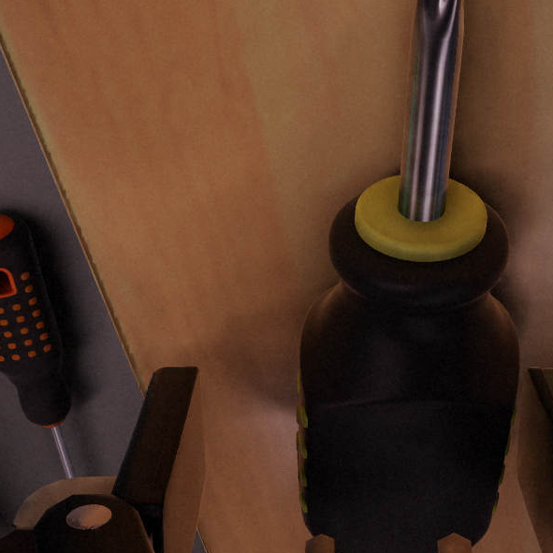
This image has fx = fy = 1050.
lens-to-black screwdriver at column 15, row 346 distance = 42.5 cm
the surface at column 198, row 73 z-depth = 14.3 cm
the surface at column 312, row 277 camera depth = 16.4 cm
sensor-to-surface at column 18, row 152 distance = 40.2 cm
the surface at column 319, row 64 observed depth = 14.1 cm
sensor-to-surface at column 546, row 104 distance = 14.3 cm
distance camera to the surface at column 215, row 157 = 15.1 cm
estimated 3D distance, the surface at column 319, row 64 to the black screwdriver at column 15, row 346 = 31.0 cm
